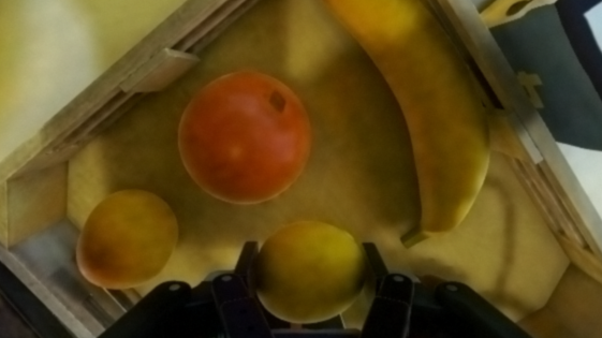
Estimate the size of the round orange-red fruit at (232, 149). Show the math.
Actual size ≈ 6.8 cm
Edge pixels: (198, 184), (291, 91)
Size in pixels = √((291 - 198)² + (184 - 91)²) = 132 px
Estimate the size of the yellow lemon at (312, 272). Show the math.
Actual size ≈ 5.2 cm
Edge pixels: (255, 272), (364, 272)
Size in pixels = 364 - 255 = 109 px
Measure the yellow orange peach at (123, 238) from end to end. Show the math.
Actual size ≈ 5.0 cm
Edge pixels: (86, 220), (168, 261)
Size in pixels = √((168 - 86)² + (261 - 220)²) = 92 px
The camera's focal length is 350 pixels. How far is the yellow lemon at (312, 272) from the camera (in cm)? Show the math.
Distance from the camera = focal length × actual size / size in pixels = 350 × 5.2 / 109 = 16.7 cm
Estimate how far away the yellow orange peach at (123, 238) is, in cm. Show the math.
Distance from the camera = focal length × actual size / size in pixels = 350 × 5.0 / 92 = 19.0 cm
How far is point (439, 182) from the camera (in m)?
0.20
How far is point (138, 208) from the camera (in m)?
0.20
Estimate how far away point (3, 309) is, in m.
0.31
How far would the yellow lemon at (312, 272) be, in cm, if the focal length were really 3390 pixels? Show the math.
Distance from the camera = focal length × actual size / size in pixels = 3390 × 5.2 / 109 = 161.7 cm
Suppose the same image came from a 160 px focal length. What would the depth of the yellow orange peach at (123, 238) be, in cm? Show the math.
Distance from the camera = focal length × actual size / size in pixels = 160 × 5.0 / 92 = 8.7 cm
